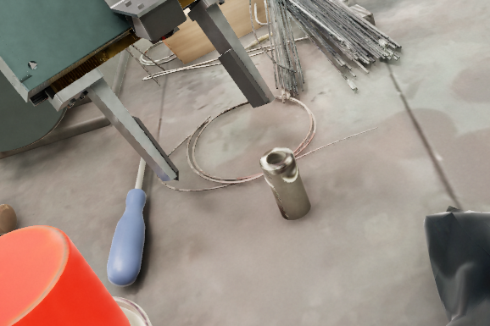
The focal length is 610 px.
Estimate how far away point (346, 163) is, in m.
0.418
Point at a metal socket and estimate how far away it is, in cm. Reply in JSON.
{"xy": [275, 174], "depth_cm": 36.4}
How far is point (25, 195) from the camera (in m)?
0.503
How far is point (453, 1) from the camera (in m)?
0.563
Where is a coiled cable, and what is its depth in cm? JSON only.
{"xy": [206, 122], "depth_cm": 51.1}
